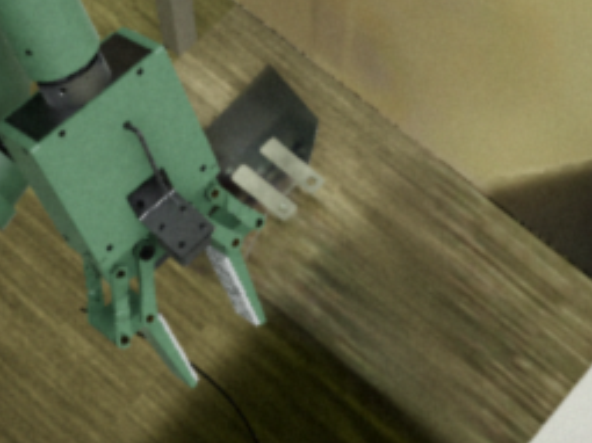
<question>Now find how far the spot at column 335, row 358 is from the spot at column 395, row 191. Answer in feet. Just the number.</question>
<answer>1.0</answer>
<question>Does the spot at column 133, row 407 lie beyond 10ft of the camera? Return a boolean.</question>
<answer>false</answer>
<question>Compare the depth of the spot at column 421, row 244 and the spot at column 377, row 103. Which is farther?</question>
<answer>spot at column 421, row 244</answer>
<question>What distance is the spot at column 395, row 191 from the camera at (feet)? Just the number.</question>
<answer>6.4</answer>
